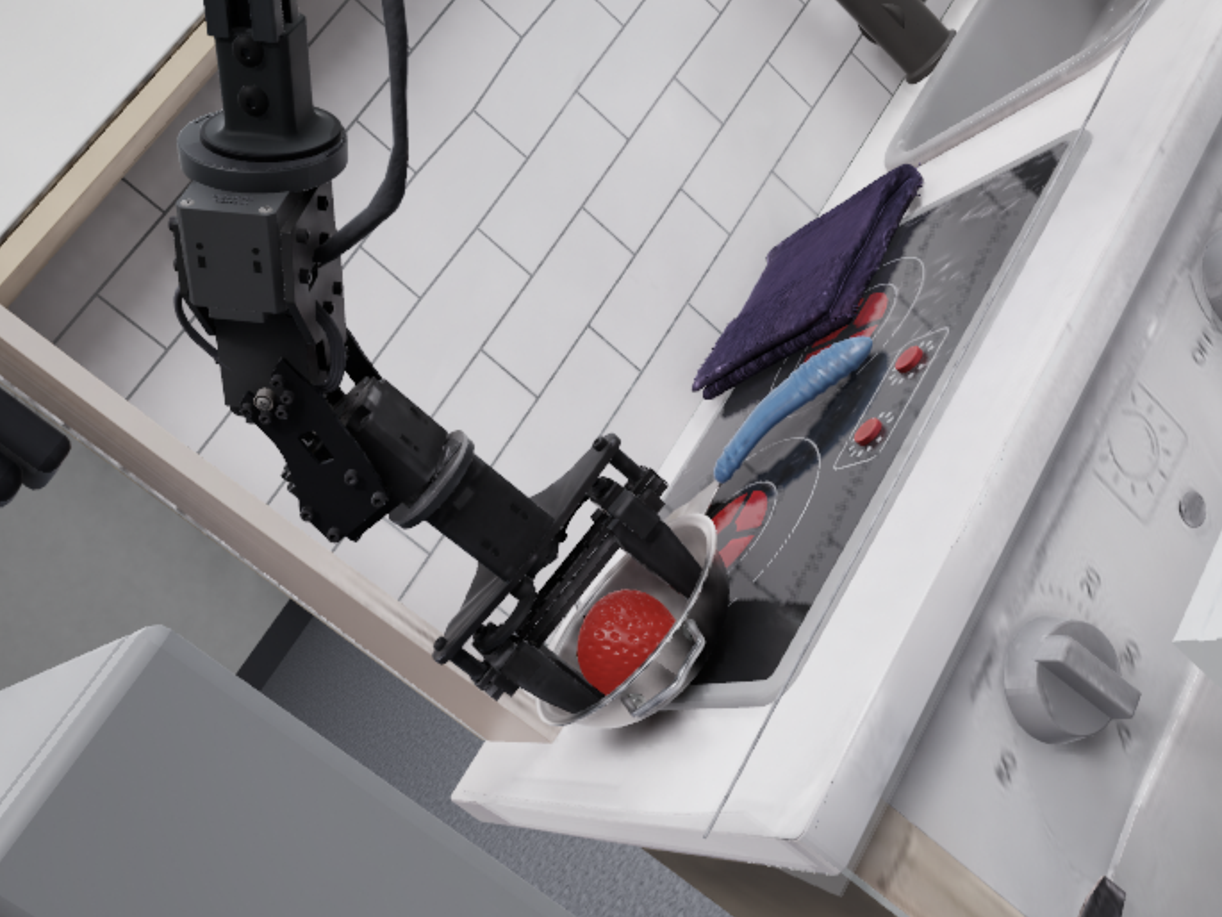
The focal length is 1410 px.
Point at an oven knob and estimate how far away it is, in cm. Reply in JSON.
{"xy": [1049, 696], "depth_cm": 44.8}
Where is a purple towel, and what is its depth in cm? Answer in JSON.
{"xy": [776, 323], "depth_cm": 66.0}
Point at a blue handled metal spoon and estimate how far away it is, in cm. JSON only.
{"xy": [828, 373], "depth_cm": 57.7}
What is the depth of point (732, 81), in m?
0.77
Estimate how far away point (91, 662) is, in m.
0.22
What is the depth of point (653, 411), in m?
0.72
